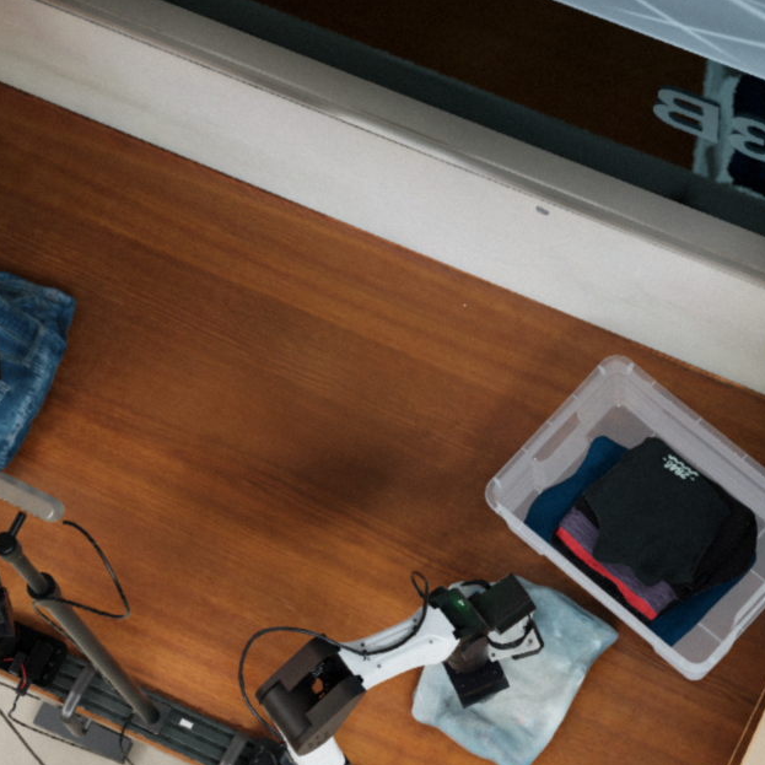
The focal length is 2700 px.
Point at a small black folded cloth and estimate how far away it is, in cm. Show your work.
Position in the image: (645, 535)
Endpoints: (605, 475), (696, 565)
Size in pixels = √((696 − 605)² + (565 − 475)²) = 128 px
Real size ≈ 17.2 cm
Depth = focal length × real size / size in pixels = 2700 × 17.2 / 128 = 362.8 cm
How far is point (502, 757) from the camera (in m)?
3.583
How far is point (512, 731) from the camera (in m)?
3.608
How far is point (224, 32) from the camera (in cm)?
356.6
